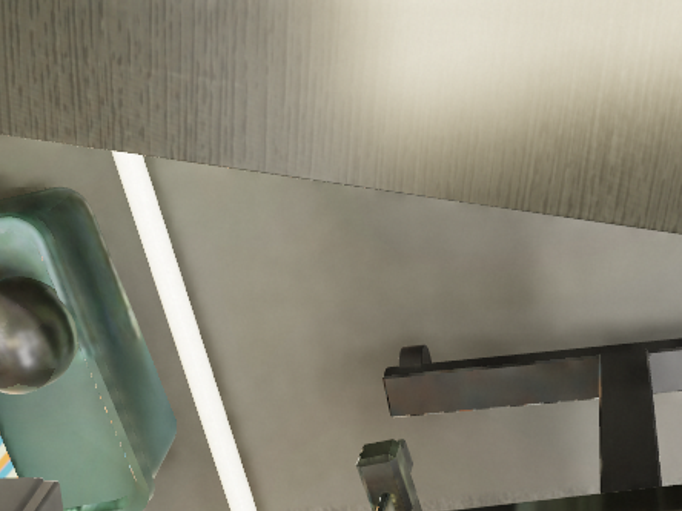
point column 334, row 79 sideways distance from gripper:
left by 2 inches
point column 243, row 48 sideways distance from gripper:
left by 3 inches
point column 243, row 48 approach depth from the jaw tips:
11 inches
forward reach from the fingertips to point column 334, row 79:
11 inches
